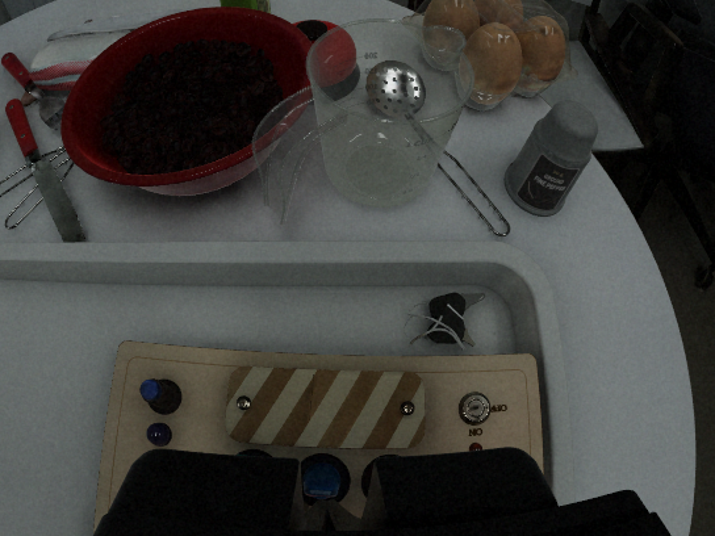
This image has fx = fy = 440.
**Question:** Not the pixel distance, the real one: how far is the grey shaker seen at (542, 196) from the clear measuring cup seen at (379, 88)? (Unit: meters) Roughly is fine.
**Answer:** 0.12

**Question:** Not the pixel distance, the real one: how far is the point at (29, 172) from the point at (673, 38)? (Unit: meters) Roughly is fine.
**Answer:** 0.99

**Question:** Not the pixel distance, the real one: how far is the point at (627, 170) from the point at (4, 158)? (Unit: meters) Roughly is fine.
**Answer:** 1.58

